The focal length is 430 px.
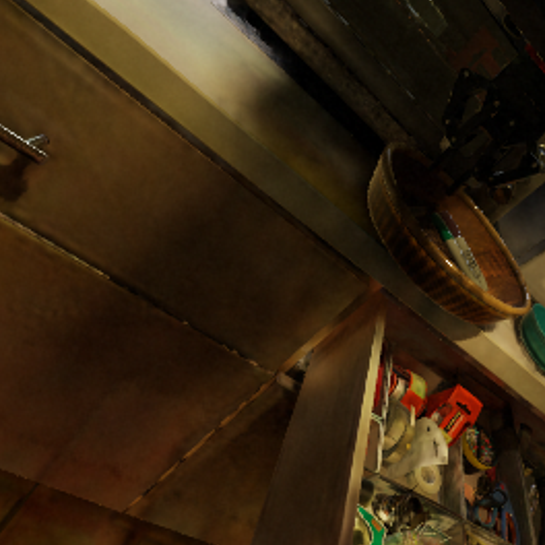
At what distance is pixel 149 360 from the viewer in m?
0.651

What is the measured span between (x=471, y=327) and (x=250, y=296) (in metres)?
0.264

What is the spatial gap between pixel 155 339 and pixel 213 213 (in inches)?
8.46

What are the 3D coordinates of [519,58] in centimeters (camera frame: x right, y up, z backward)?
(23.6, 20.0, -38.3)

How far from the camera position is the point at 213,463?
2.496 feet

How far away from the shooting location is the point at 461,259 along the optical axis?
0.503 m

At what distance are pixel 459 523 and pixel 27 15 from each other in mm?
639

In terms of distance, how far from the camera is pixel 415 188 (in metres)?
0.562

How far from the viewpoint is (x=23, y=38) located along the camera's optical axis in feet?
1.508

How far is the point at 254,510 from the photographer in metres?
0.830

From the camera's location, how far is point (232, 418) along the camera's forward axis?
683mm

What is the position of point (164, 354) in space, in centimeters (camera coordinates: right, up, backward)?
(-12.1, -11.9, -63.6)

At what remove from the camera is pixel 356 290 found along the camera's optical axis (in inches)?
19.24

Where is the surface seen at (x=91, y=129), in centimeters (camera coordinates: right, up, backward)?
(-13.7, 11.6, -48.5)

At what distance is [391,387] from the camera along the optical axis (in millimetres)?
555
